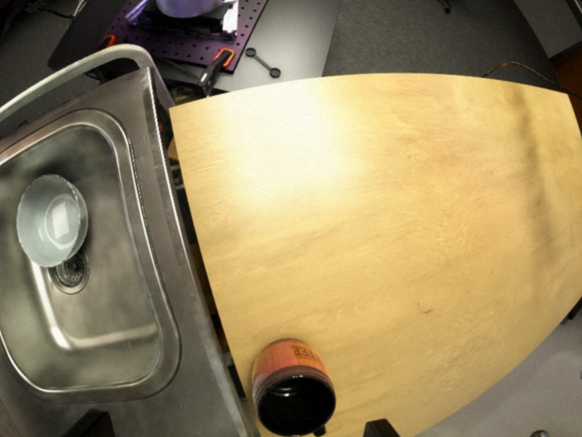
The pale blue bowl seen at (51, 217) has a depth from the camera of 41.1 centimeters.
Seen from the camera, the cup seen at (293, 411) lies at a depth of 28.9 centimeters.
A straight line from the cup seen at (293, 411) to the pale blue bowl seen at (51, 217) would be 57.4 centimeters long.
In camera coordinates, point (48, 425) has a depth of 25.7 centimeters.
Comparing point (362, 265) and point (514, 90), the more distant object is point (514, 90).
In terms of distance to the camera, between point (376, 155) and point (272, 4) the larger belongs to point (272, 4).
